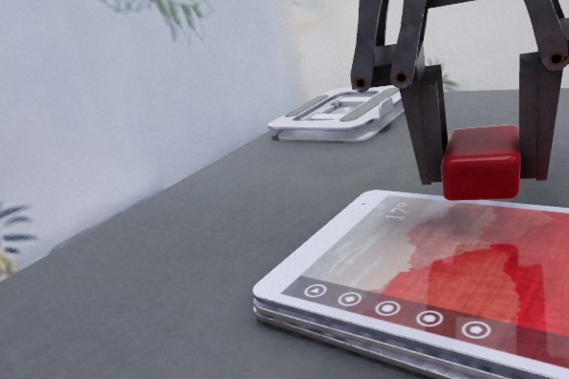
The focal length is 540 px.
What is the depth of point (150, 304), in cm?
33.1
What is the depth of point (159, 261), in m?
0.380
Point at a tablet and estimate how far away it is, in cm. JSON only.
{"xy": [524, 294], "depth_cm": 23.5}
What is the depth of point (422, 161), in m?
0.277
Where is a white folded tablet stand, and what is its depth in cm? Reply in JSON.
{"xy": [354, 124], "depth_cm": 51.2}
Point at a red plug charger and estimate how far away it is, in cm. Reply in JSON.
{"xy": [495, 176], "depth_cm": 25.4}
